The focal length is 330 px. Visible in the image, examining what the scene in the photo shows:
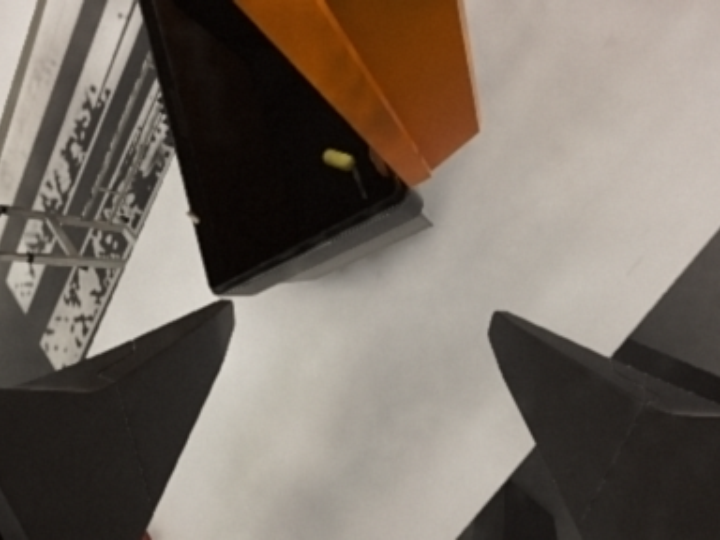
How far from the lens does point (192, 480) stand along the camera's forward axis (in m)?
0.46

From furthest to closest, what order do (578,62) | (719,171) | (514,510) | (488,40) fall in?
(514,510), (488,40), (578,62), (719,171)

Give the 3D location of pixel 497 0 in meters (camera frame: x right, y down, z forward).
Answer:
(0.131, -0.260, 0.330)

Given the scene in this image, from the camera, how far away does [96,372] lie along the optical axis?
60 mm

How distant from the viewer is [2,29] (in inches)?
32.72

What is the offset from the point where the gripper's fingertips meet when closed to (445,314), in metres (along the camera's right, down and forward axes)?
(0.082, 0.027, 0.221)

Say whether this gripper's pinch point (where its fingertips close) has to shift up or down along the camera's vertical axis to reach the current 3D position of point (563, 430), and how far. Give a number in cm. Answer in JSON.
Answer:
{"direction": "down", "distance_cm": 2.1}

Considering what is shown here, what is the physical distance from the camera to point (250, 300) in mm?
434

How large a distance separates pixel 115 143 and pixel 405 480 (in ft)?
5.64

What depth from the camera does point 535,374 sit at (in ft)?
0.30

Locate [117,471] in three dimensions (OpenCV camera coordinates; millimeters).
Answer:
(-46, 38, 59)

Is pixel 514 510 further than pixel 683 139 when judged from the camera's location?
Yes

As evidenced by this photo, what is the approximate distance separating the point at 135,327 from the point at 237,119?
384mm

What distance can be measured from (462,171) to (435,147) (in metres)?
0.20

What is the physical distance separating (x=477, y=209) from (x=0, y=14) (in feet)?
4.46

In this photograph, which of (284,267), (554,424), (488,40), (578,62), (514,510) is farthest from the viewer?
(514,510)

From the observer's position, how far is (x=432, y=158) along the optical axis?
0.16m

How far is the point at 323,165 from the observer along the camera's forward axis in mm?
394

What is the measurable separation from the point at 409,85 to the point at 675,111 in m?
0.29

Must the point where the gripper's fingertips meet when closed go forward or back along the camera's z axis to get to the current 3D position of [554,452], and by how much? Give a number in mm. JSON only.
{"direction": "back", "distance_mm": 28}

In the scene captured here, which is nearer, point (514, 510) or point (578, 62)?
point (578, 62)

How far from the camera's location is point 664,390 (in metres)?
0.07

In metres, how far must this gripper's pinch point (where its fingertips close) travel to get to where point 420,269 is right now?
0.24

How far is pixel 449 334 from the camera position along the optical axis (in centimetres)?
33.1

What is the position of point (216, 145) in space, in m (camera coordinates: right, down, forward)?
(-0.147, -0.127, 0.328)

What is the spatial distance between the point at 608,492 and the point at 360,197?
0.33m

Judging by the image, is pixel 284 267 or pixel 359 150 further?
pixel 359 150
